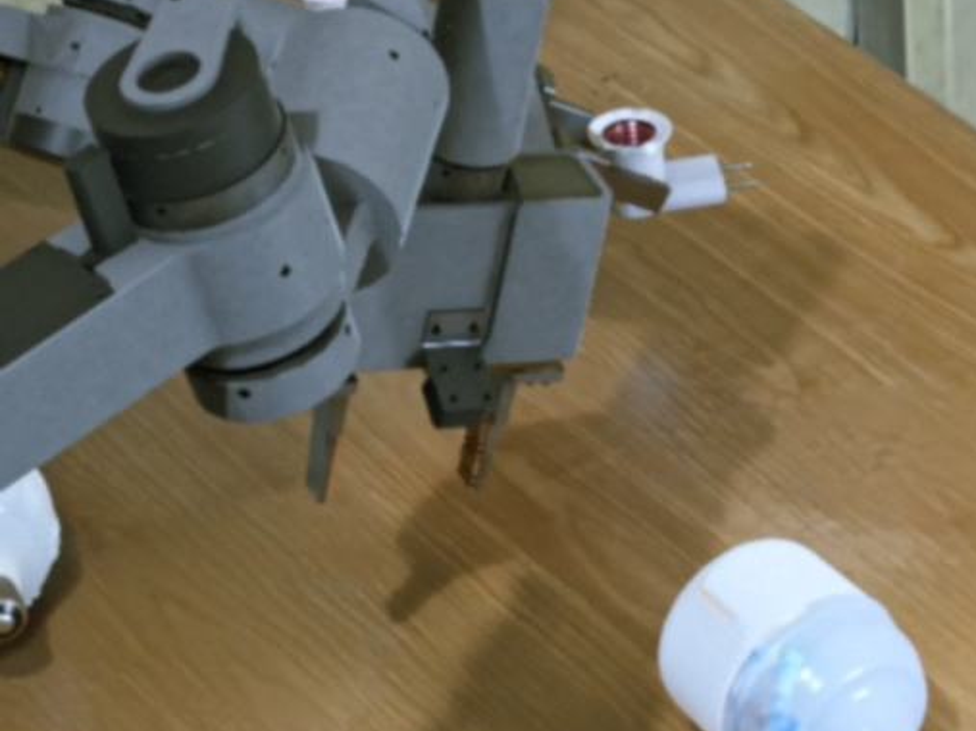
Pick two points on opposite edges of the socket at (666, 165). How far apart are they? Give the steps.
Actual size ≈ 8.0 cm
Edges: (589, 125), (725, 197)
Apparent size = √((725 - 589)² + (197 - 125)²) = 154 px
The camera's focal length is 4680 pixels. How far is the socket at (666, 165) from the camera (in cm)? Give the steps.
Distance from the camera = focal length · actual size / apparent size = 4680 · 8.0 / 154 = 243.1 cm
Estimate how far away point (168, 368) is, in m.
1.689
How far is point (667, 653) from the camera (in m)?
2.106
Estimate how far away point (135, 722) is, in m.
2.188
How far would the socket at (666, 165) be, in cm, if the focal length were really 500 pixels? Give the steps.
Distance from the camera = focal length · actual size / apparent size = 500 · 8.0 / 154 = 26.0 cm
